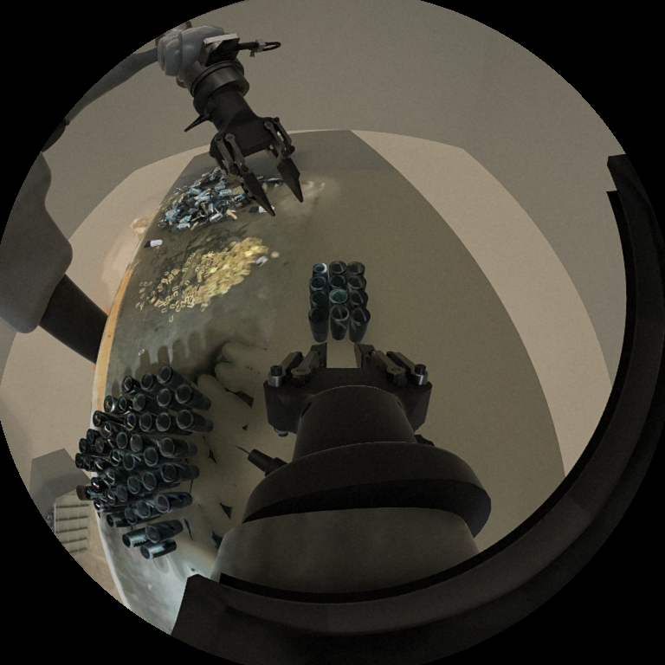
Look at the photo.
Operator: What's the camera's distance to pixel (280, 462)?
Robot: Roughly 73 mm
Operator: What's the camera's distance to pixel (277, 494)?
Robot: Roughly 38 mm
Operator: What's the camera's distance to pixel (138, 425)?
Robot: Roughly 199 mm
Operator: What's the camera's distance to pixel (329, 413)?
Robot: Roughly 78 mm
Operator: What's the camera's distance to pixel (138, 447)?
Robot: Roughly 192 mm
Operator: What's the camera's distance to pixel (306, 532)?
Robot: Roughly 27 mm
